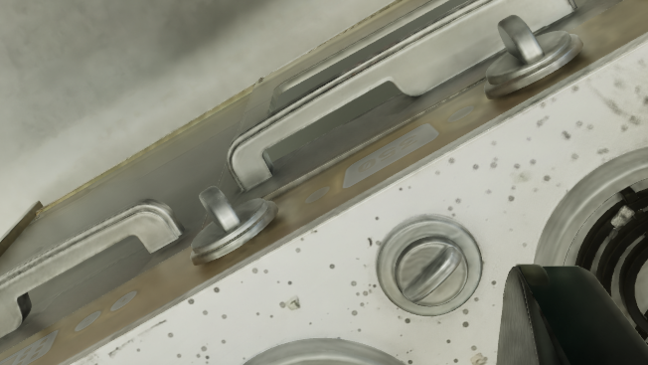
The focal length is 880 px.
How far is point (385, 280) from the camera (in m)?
0.445
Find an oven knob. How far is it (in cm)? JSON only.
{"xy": [239, 218], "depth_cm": 48.5}
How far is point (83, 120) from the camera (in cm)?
102.9
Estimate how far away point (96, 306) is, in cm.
54.7
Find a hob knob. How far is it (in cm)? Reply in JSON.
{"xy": [430, 263], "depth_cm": 43.5}
